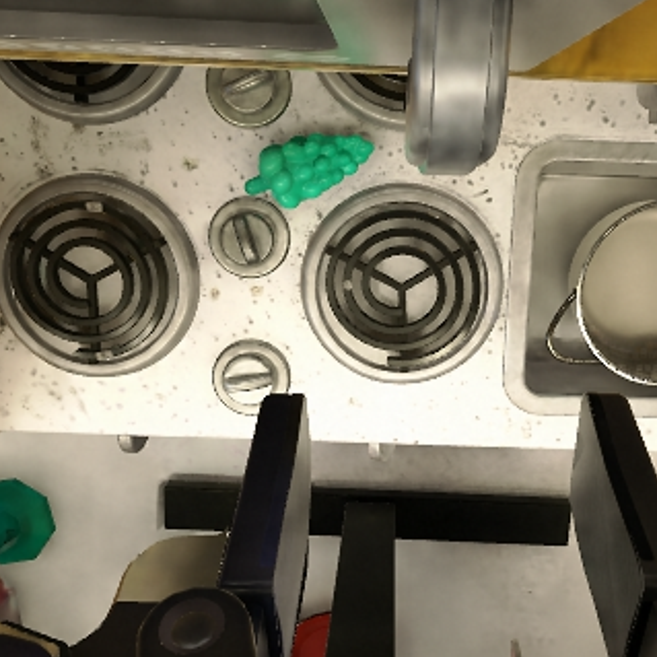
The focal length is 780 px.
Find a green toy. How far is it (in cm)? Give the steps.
Position in the image: (334, 159)
Endpoints: (247, 192), (362, 139)
Apparent span = sqrt((362 - 247)^2 + (192 - 139)^2) = 127 px
True span ≈ 7.8 cm
Depth = focal length * true span / apparent span = 780 * 7.8 / 127 = 47.9 cm
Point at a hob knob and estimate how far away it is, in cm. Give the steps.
Position in the image: (254, 377)
Endpoints: (222, 379), (273, 379)
Apparent span = 273 - 222 = 51 px
True span ≈ 3.3 cm
Depth = focal length * true span / apparent span = 780 * 3.3 / 51 = 50.5 cm
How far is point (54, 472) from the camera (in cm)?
116.0
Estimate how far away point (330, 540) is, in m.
1.190
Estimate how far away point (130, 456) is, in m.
1.154
